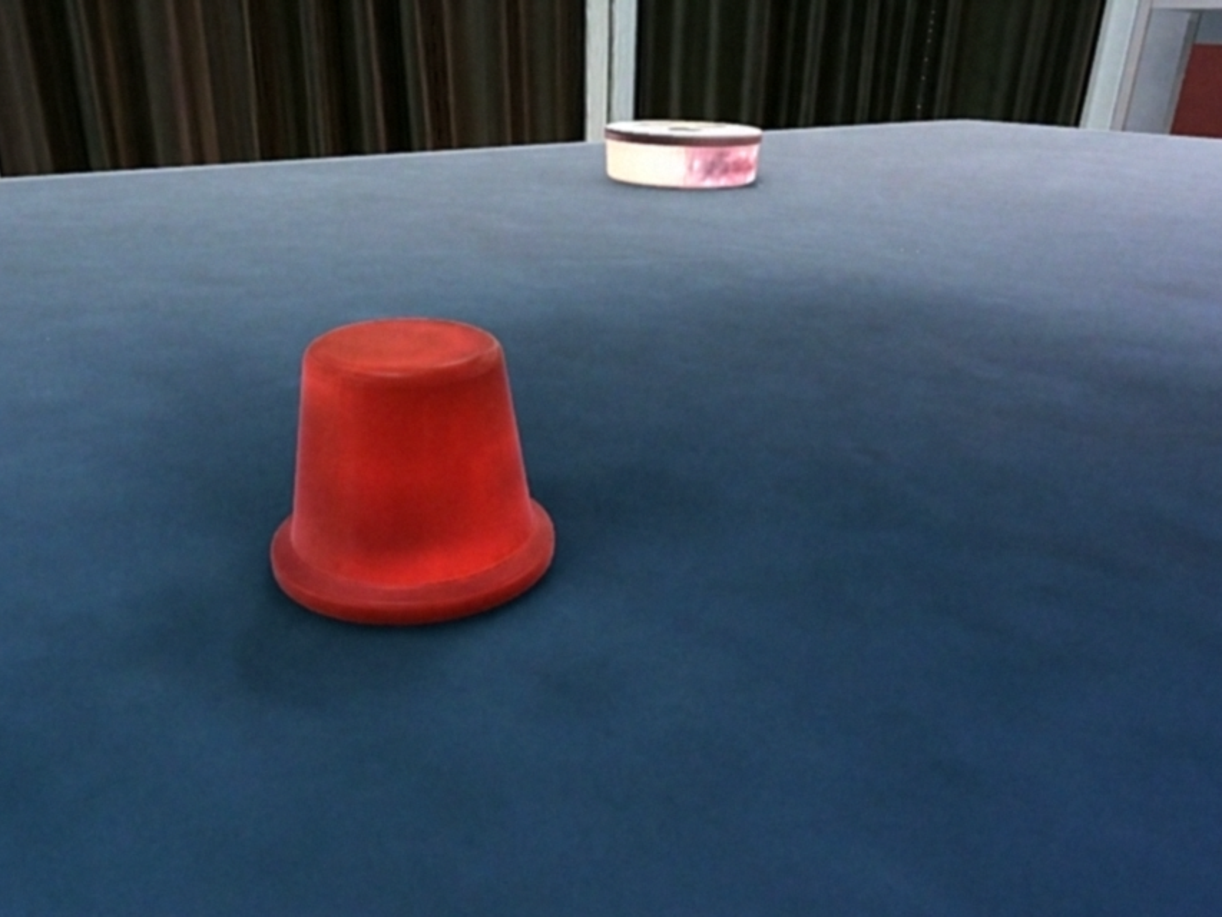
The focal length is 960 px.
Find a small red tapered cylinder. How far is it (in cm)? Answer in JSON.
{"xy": [440, 520], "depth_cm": 10.2}
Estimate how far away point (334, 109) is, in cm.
68.7
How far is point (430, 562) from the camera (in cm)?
10.3
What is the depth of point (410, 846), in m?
0.075
